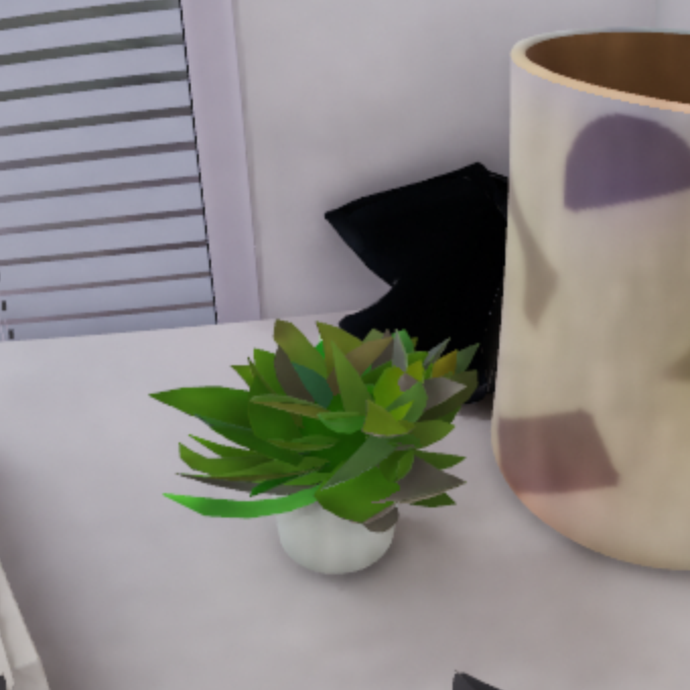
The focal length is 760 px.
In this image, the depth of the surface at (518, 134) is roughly 281 mm.
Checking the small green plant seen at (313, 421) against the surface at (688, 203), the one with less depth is the surface at (688, 203).
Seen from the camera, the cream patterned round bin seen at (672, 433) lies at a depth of 264 mm.
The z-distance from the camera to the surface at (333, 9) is 407 mm.
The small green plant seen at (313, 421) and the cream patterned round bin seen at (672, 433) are 134 mm apart.
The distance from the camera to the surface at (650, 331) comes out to 250 mm.
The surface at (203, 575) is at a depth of 308 mm.
